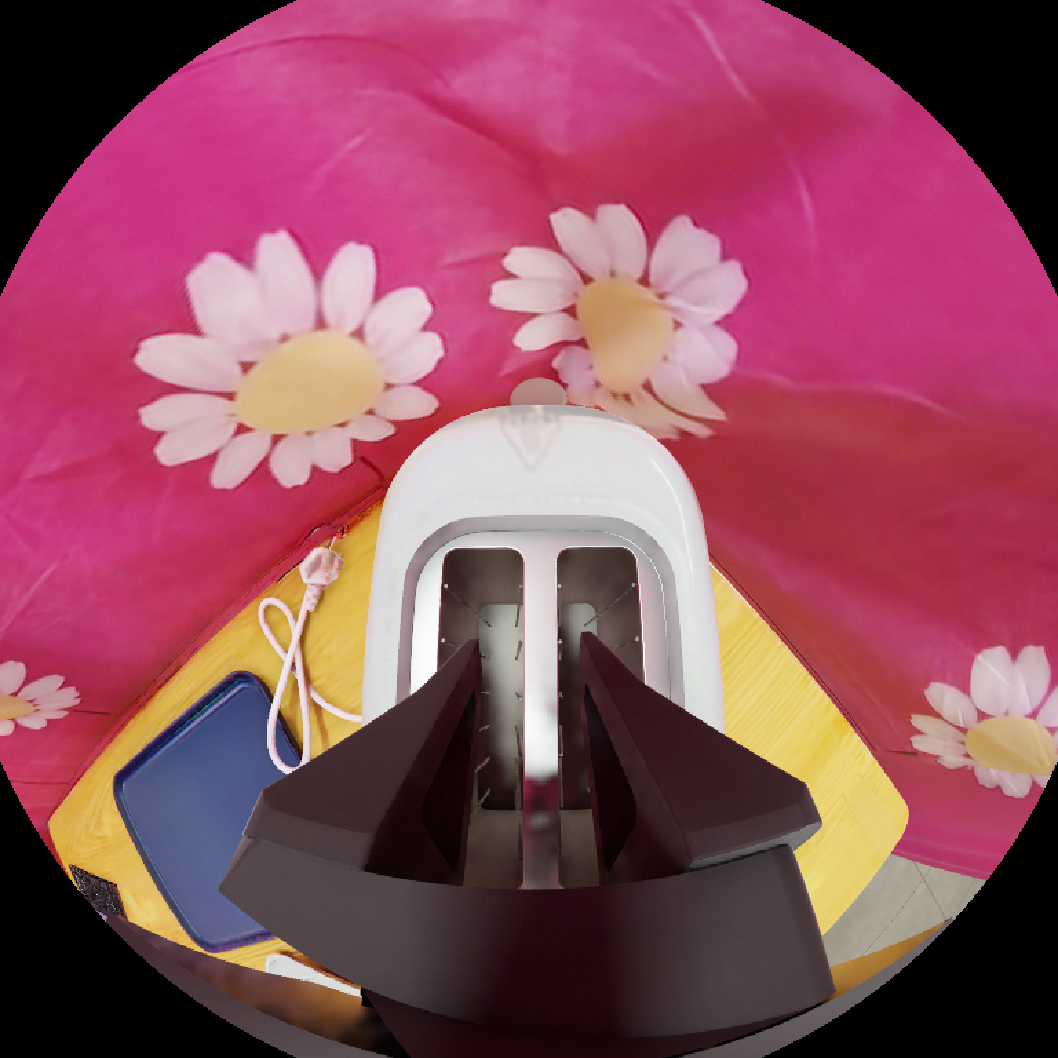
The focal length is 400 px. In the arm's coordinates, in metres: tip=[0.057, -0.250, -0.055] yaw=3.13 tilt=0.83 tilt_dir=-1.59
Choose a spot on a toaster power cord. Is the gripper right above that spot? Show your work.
Toaster power cord: at (273, 717)
Going straight down, the gripper lands at: (530, 658)
Gap right in the image ≈ -0.188 m
Gap up in the image ≈ -0.047 m
Image right, in the arm's axes = (cos(yaw), sin(yaw)) = (cos(3.13), sin(3.13)) = (-1.000, 0.012)
Image up, in the arm's axes = (-sin(yaw), cos(yaw)) = (-0.012, -1.000)
Move = gap right × image right + gap up × image up = -0.188 × (-1.000, 0.012) + (-0.047) × (-0.012, -1.000) = (0.189, 0.045) m
New position = tip + move = (0.057, -0.250) + (0.189, 0.045) = (0.246, -0.205) m
Distance to move = √(0.189² + 0.045²) = 0.194 m
Lined up (within 0.02 m)? 0.194 ≥ 0.02, so no
